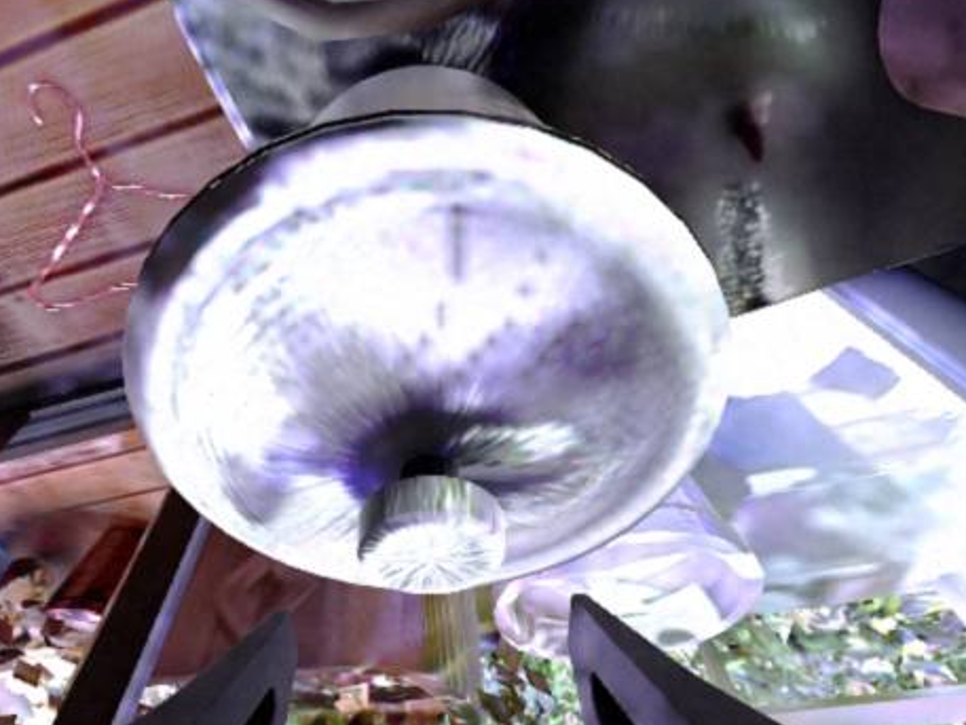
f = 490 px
Left or right: where is the point at <943, 191> relative to the jaws? Answer in a sentence.
Answer: Relative to the end effector, the point at <943, 191> falls on the right.
Advance the TCP 2 centimetres along its approach direction: would it remain short of the round lid near <459, 406>?
Answer: yes
Shift needed to aim at the round lid near <459, 406>, excluding any forward motion (centimetres)? Answer in a sentence.
Answer: To center the round lid near <459, 406> on the tool axis, the gripper moves 1 centimetre right and 4 centimetres up.
Q: Based on the wrist camera image, which vertical direction must the end effector shift to point directly at the point at <943, 191>? Answer in a sentence.
Answer: In this camera frame, the fingers aim at the point at <943, 191> once they move up.
